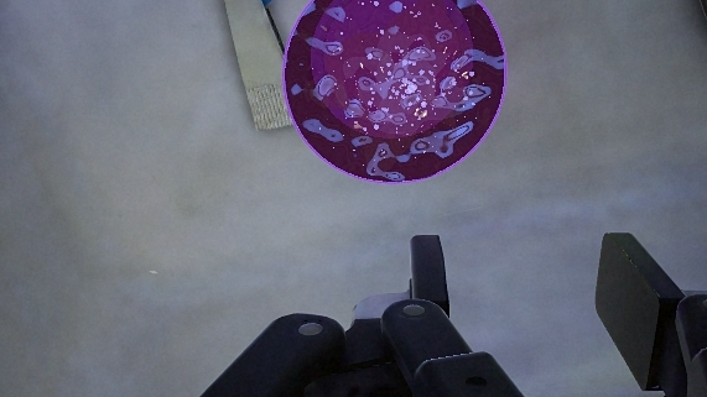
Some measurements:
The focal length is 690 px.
For the TCP to aim directly at the purple bowl at column 384, row 76, the required in-plane correction is 33 mm to the left and 10 mm up.
For the TCP to aim directly at the white-handled utensil at column 256, row 56, the required in-plane correction is 107 mm to the left and 17 mm up.
For the TCP to aim directly at the surface at column 71, row 38, the required in-plane correction is 217 mm to the left and 25 mm up.
The white-handled utensil at column 256, row 56 sits 400 mm from the camera.
From the fingertips, the distance to the surface at column 549, row 140 comes to 292 mm.
Seen from the camera, the purple bowl at column 384, row 76 lies at a depth of 375 mm.
Moving straight along its axis, the tool tip reaches the level of the surface at column 71, row 38 after 267 mm.
